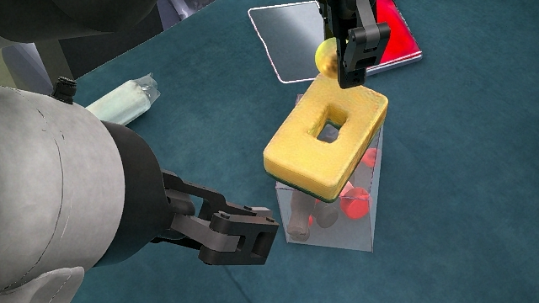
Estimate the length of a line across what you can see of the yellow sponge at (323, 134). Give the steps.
True span ≈ 7.2 cm
Opposite edges: (289, 113), (361, 157)
Apparent span = √((361 − 289)² + (157 − 113)²) = 84 px
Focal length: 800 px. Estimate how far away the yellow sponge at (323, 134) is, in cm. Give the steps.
Distance = focal length × true span / apparent span = 800 × 7.2 / 84 = 68.6 cm
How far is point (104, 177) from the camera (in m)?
0.34
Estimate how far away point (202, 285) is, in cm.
72.7
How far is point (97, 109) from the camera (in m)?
0.82
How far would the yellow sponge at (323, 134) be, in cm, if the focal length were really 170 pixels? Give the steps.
Distance = focal length × true span / apparent span = 170 × 7.2 / 84 = 14.6 cm
